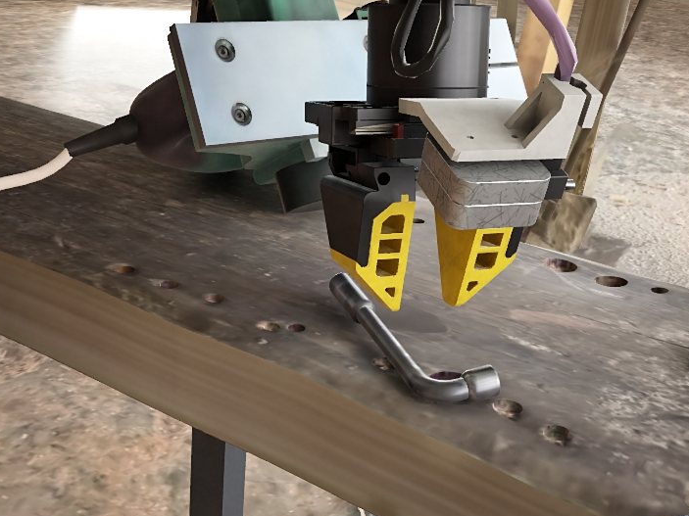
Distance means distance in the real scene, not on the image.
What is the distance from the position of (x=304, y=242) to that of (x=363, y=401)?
0.677 feet

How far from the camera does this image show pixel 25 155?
2.680 ft

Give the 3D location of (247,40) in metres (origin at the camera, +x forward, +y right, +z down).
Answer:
(0.647, -0.059, -0.133)

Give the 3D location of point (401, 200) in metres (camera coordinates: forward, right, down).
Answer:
(0.476, 0.025, -0.026)

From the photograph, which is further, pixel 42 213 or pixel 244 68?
pixel 42 213

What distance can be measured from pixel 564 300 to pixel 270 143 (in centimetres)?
20.3

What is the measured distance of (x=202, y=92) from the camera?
2.030 feet

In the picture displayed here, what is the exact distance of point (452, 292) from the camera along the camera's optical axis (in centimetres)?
52.4

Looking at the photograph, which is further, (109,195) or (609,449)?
(109,195)

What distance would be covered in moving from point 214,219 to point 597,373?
28.9 centimetres

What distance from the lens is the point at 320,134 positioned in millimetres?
493

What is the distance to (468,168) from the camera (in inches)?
16.43

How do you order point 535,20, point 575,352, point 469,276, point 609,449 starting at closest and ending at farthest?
point 609,449 < point 469,276 < point 575,352 < point 535,20

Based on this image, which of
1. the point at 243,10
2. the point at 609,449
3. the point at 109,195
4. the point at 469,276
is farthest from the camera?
the point at 109,195

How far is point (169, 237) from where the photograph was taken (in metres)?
0.669

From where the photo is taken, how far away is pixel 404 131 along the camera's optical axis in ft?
1.530

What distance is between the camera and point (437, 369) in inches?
20.58

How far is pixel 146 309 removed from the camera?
566 mm

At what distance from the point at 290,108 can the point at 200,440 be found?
54.5 centimetres

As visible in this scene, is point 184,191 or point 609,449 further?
point 184,191

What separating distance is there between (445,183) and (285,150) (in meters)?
0.289

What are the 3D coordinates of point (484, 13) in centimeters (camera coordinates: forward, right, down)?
(48.1, 6.3, -11.1)

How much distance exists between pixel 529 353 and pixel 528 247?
0.174 metres
